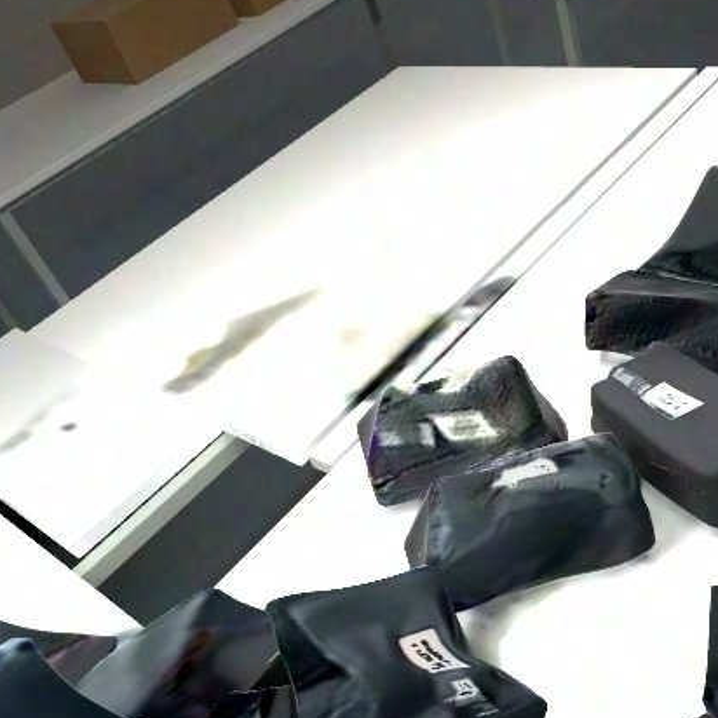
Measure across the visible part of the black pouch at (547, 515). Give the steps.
True span ≈ 29.8 cm
Edges: (406, 557), (641, 488)
Span in pixels = √((641 - 406)² + (557 - 488)²) = 245 px
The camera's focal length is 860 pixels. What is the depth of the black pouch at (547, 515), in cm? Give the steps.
Depth = focal length × true span / span in pixels = 860 × 29.8 / 245 = 104.6 cm
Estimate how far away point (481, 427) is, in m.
1.122
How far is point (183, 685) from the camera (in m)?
0.944
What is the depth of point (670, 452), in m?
0.988
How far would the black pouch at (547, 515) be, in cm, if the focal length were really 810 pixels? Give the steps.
Depth = focal length × true span / span in pixels = 810 × 29.8 / 245 = 98.5 cm
